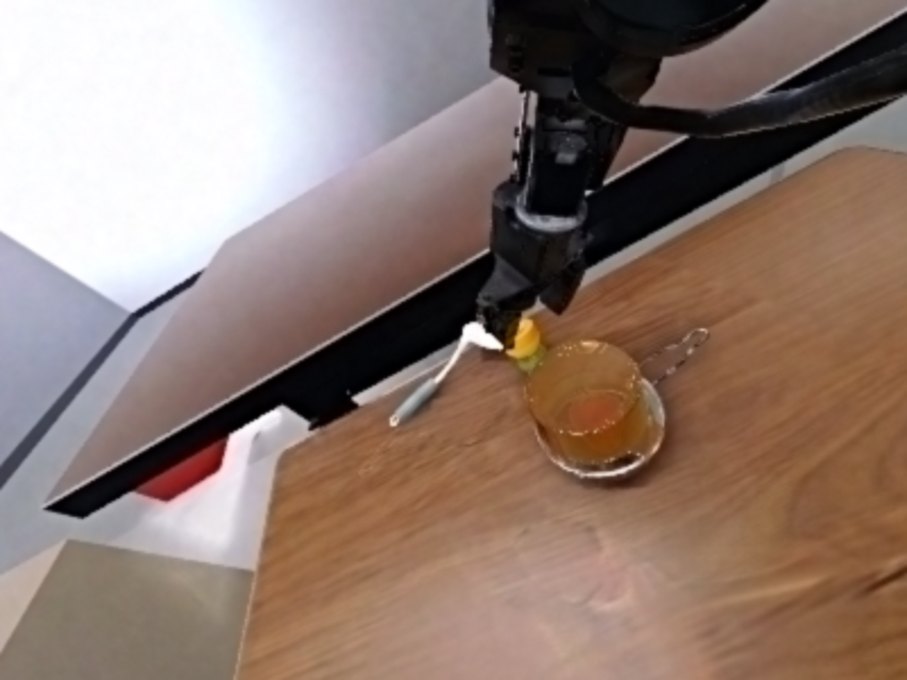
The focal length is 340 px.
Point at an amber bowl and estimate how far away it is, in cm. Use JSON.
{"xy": [595, 413], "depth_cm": 21.4}
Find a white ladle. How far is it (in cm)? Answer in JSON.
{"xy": [475, 332], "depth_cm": 36.9}
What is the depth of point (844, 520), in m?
0.189
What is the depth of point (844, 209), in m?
0.313
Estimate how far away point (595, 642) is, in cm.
20.0
